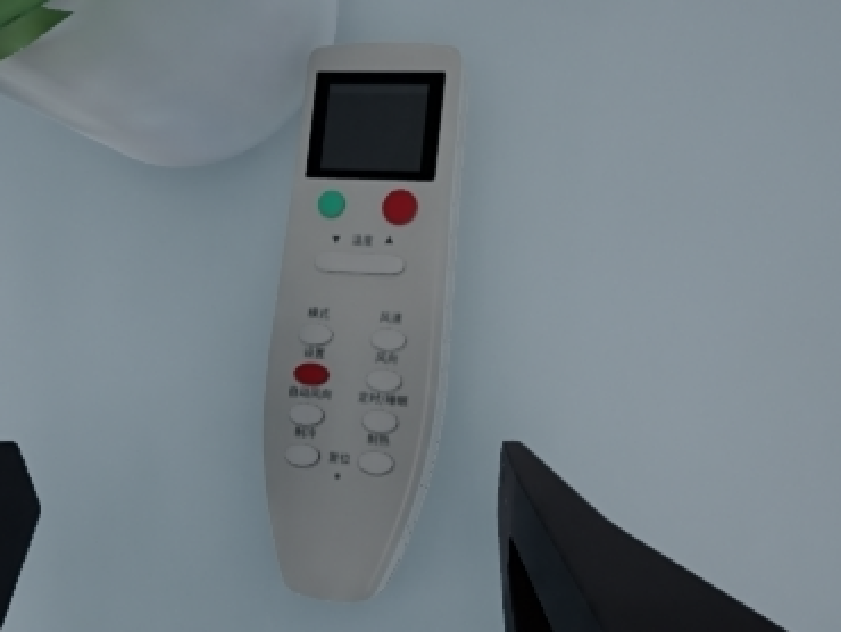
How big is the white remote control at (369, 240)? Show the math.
Real size ≈ 12.9 cm
Edges: (332, 602), (390, 40)
Apparent size = sqrt((390 - 332)^2 + (602 - 40)^2) = 565 px
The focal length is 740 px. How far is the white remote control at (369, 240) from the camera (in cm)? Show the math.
Depth = focal length * real size / apparent size = 740 * 12.9 / 565 = 16.9 cm
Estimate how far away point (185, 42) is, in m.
0.142
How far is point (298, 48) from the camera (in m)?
0.175
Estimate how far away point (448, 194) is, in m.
0.167
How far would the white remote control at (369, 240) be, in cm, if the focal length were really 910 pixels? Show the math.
Depth = focal length * real size / apparent size = 910 * 12.9 / 565 = 20.8 cm
